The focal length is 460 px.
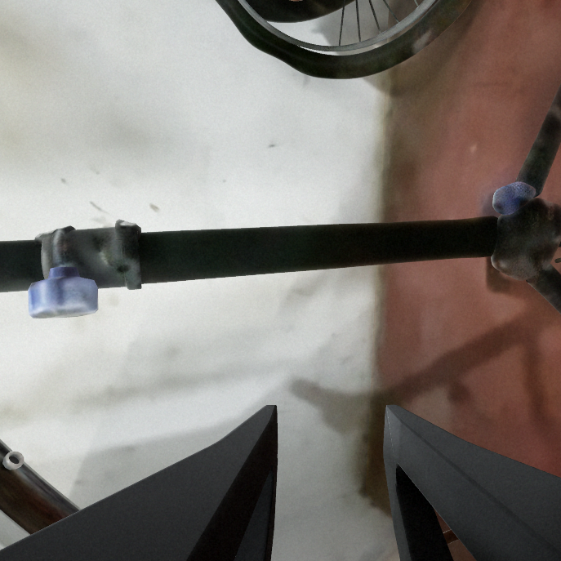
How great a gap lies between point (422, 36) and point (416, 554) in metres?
1.131

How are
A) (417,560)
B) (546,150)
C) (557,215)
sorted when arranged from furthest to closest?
1. (546,150)
2. (557,215)
3. (417,560)

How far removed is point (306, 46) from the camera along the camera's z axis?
3.494 feet

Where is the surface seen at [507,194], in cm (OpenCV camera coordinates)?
(23.0, -8.7, 45.2)

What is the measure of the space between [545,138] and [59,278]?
1.959ft

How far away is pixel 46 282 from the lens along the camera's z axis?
13.15 inches

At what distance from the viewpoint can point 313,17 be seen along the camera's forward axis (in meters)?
1.148

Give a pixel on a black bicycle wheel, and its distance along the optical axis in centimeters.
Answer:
[229, 2], 104.8 centimeters

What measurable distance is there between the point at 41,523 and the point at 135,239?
0.799ft

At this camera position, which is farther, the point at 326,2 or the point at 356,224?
the point at 326,2

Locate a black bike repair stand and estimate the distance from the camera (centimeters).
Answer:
[518, 252], 48.5 centimeters

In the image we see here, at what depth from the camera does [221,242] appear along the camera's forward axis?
1.336 feet

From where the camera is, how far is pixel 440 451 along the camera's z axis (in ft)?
0.227

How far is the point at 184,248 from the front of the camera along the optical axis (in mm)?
396

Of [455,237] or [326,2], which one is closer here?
[455,237]

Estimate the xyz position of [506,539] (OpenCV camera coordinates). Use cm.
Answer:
(2.4, 2.7, 4.8)

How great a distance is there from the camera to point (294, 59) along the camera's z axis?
1067mm

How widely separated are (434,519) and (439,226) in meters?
0.428

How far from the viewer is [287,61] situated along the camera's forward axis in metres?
1.078
